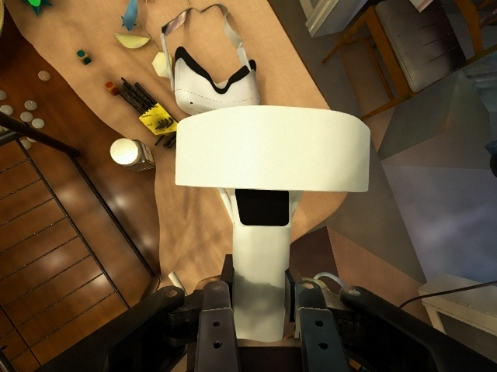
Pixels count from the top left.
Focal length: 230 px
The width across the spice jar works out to 5.6 cm.
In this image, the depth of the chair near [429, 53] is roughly 111.3 cm.
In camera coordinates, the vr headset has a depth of 41.2 cm.
